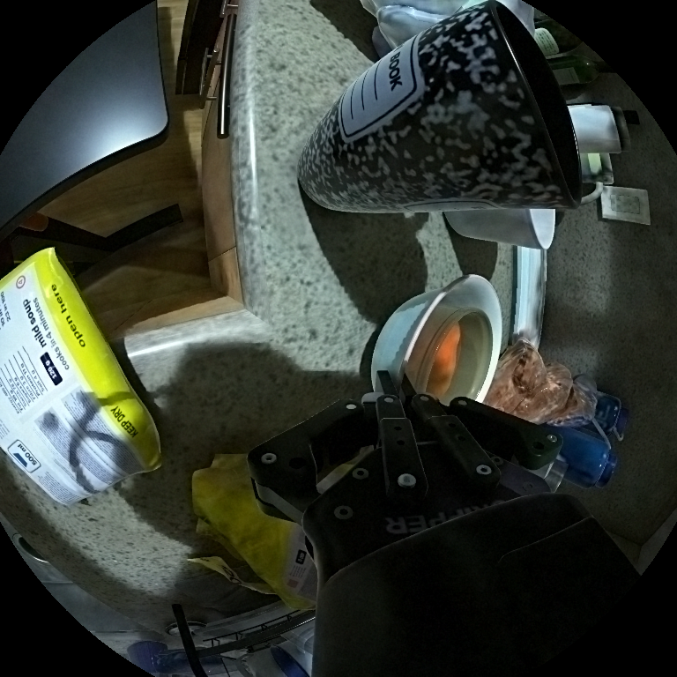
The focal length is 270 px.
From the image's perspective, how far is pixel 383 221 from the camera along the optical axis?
0.682ft

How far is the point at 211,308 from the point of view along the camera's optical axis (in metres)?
0.359

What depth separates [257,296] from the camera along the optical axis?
172mm

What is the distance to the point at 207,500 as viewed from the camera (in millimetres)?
152

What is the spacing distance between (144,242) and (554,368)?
1221 millimetres

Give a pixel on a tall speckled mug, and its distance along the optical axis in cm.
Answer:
(473, 146), 5.6 cm

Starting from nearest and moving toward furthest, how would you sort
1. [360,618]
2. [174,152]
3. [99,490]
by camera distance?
[360,618] → [99,490] → [174,152]

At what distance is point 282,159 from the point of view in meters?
0.152

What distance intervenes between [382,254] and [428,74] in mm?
169

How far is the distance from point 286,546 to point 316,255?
0.707ft

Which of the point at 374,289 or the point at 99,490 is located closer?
the point at 99,490

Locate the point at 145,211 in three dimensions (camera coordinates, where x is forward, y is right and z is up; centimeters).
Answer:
(69.6, -69.4, 45.7)

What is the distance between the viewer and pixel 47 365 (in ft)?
0.255

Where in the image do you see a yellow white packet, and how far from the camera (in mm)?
(72, 389), 88 mm

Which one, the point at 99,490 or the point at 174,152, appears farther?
the point at 174,152

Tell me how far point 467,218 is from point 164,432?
31.6 centimetres

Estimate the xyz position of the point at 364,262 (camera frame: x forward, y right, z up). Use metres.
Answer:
(0.208, 0.021, 0.062)

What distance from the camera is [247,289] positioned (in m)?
0.172

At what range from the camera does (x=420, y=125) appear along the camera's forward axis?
0.204ft
